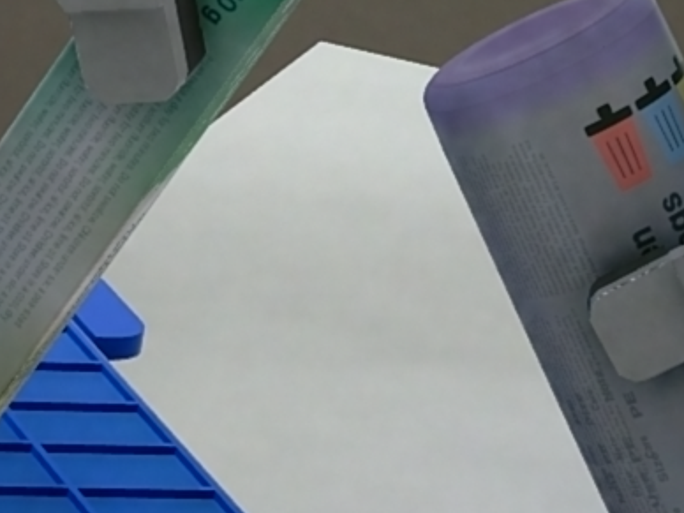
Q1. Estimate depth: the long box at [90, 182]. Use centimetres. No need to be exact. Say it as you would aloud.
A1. one hundred centimetres

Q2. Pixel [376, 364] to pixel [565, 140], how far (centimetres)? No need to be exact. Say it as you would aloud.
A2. forty-six centimetres

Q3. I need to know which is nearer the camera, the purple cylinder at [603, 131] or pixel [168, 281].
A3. the purple cylinder at [603, 131]

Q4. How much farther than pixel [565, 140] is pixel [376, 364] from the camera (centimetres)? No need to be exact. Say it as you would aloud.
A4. forty-five centimetres

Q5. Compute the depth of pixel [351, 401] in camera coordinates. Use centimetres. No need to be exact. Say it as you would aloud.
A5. one hundred forty-five centimetres

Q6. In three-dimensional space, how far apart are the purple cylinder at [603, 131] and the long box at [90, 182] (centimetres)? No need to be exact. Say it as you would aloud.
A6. ten centimetres

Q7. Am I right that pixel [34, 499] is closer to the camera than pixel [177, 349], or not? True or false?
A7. true

